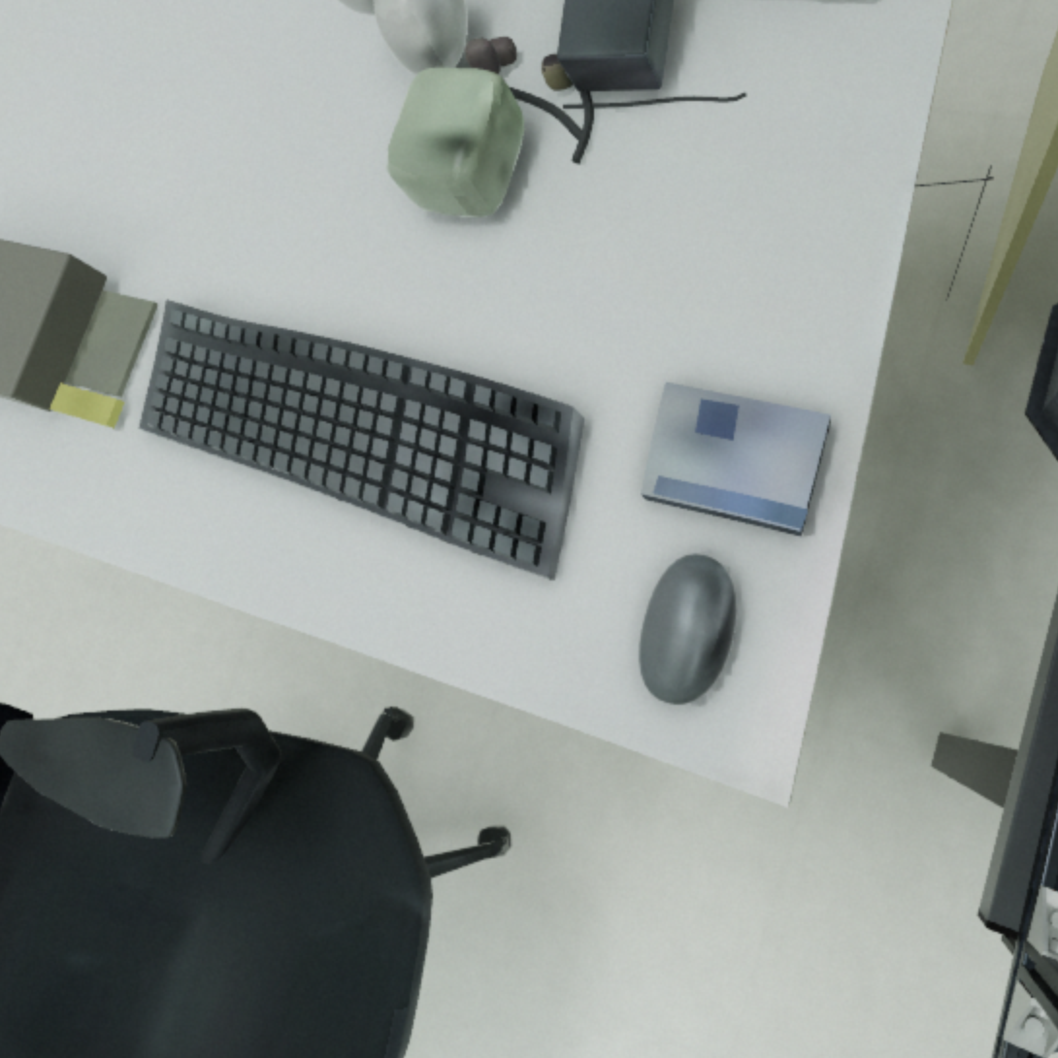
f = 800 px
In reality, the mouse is 5.7 cm wide.
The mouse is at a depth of 48.4 cm.
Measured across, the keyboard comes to 11.5 cm.
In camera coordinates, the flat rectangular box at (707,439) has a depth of 52.3 cm.
